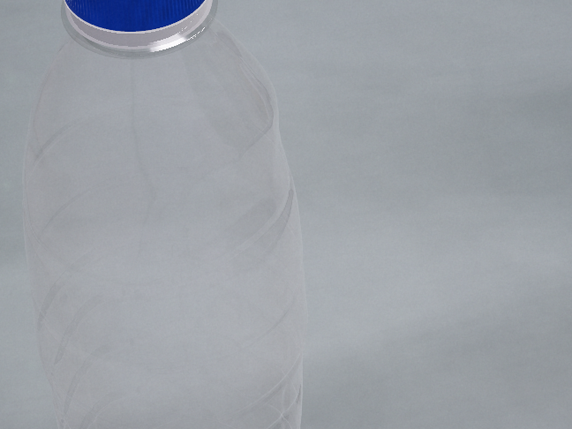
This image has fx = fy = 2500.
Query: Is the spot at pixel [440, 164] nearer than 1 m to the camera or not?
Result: yes
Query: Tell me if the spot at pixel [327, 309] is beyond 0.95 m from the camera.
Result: no
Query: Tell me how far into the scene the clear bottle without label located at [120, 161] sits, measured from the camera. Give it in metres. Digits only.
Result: 0.511
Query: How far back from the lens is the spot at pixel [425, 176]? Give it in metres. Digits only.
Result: 0.743
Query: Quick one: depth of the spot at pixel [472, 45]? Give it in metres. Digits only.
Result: 0.779
